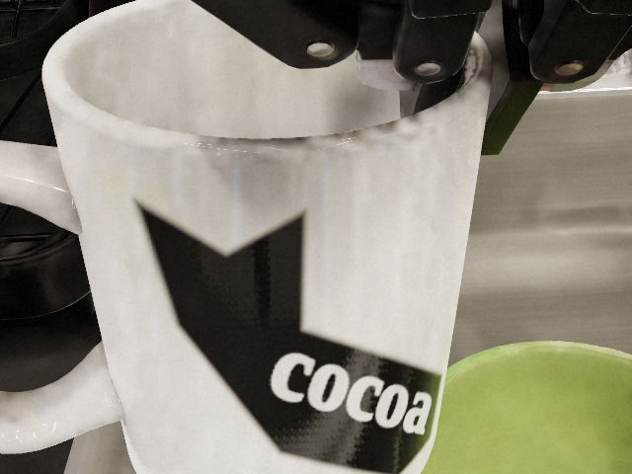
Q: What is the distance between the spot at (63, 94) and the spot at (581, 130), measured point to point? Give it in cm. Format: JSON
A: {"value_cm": 41.7}
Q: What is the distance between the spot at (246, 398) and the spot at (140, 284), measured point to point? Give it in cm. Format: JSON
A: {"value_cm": 3.0}
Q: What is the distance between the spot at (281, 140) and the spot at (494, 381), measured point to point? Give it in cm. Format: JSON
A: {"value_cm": 26.0}
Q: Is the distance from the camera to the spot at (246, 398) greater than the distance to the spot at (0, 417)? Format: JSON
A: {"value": false}
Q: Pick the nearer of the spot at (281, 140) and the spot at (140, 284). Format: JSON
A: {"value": "spot at (281, 140)"}
